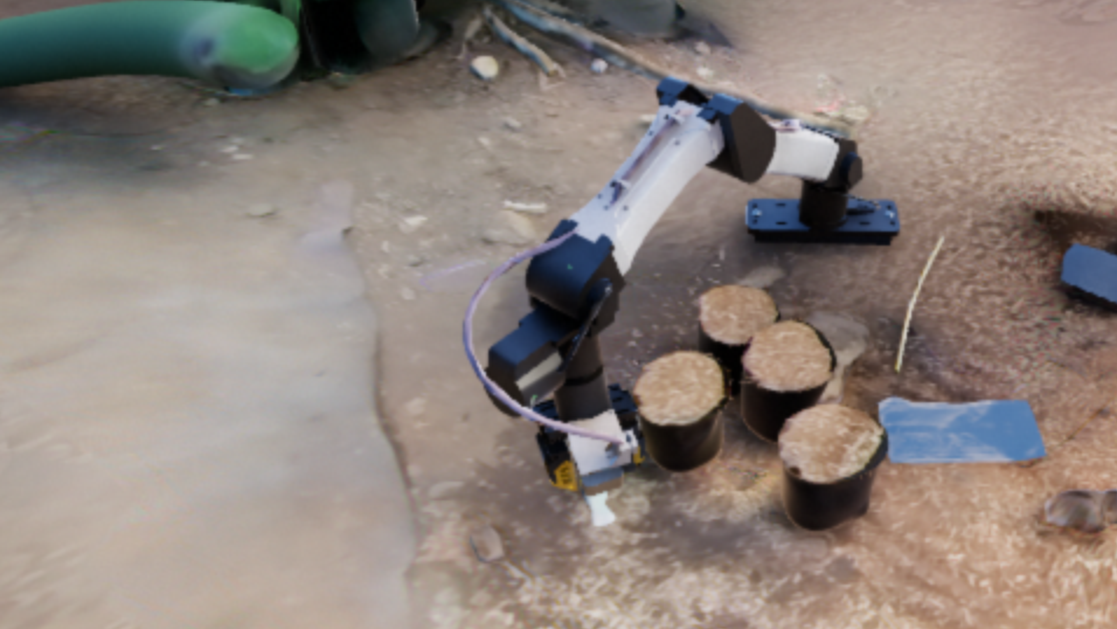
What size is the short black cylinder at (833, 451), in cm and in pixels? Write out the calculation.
Real span ≈ 12.5 cm
Edges: (833, 405), (833, 527)
Span in the image = 527 - 405 = 122 px
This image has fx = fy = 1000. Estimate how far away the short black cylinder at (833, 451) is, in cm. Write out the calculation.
Distance = focal length * real span / span in the image = 1000 * 12.5 / 122 = 102.5 cm
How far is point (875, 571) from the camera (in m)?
0.997
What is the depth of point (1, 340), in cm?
130.5
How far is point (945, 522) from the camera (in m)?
1.025
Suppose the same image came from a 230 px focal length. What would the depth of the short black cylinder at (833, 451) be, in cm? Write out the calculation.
Distance = focal length * real span / span in the image = 230 * 12.5 / 122 = 23.6 cm
